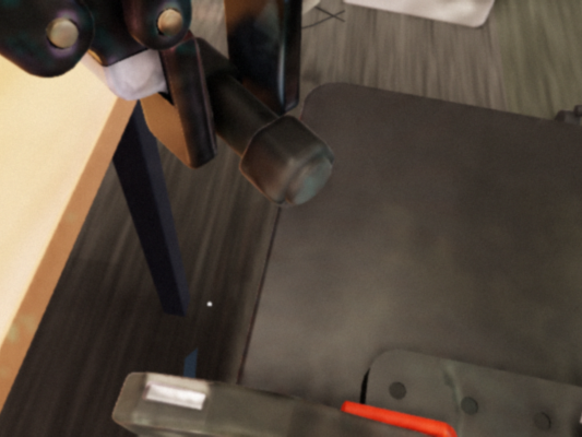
**Question:** What depth does the camera see the spot at pixel 292,125 at?
a. 233 mm
b. 64 mm
c. 122 mm
**Answer:** c. 122 mm

**Question:** Identify the one closer to the camera: the spot at pixel 553,416 or the dark cylinder at 286,148.
a. the spot at pixel 553,416
b. the dark cylinder at 286,148
**Answer:** b. the dark cylinder at 286,148

**Question:** Which one is farther, camera-wise: the spot at pixel 367,228 or the spot at pixel 4,367?
a. the spot at pixel 4,367
b. the spot at pixel 367,228
**Answer:** b. the spot at pixel 367,228

**Question:** What is the Euclidean distance between the dark cylinder at 286,148 and the spot at pixel 389,19?
a. 686 mm
b. 1467 mm
**Answer:** b. 1467 mm

**Question:** camera to the spot at pixel 535,39 distance pls
a. 2130 mm
b. 1452 mm
**Answer:** b. 1452 mm

**Question:** Let me know the depth of the spot at pixel 389,19.
a. 787 mm
b. 1454 mm
**Answer:** b. 1454 mm

**Question:** Find the distance between the spot at pixel 324,14 and the camera.
a. 1443 mm
b. 2842 mm
c. 372 mm
d. 733 mm
**Answer:** a. 1443 mm

